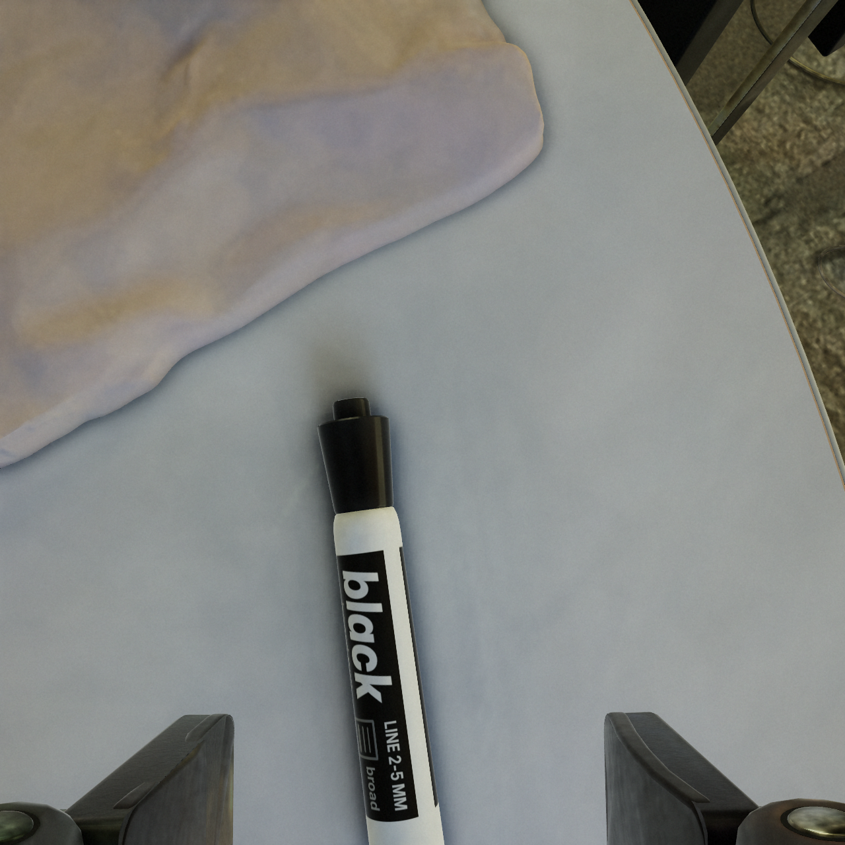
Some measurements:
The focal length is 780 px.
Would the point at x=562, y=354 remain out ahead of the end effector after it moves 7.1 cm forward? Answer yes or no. yes
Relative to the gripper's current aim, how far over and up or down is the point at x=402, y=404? left 0 cm, up 7 cm
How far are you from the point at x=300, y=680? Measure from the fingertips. approx. 11 cm
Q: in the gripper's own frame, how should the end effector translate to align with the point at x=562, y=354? right 4 cm, up 8 cm
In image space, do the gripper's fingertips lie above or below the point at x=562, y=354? below
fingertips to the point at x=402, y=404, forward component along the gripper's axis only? approx. 11 cm
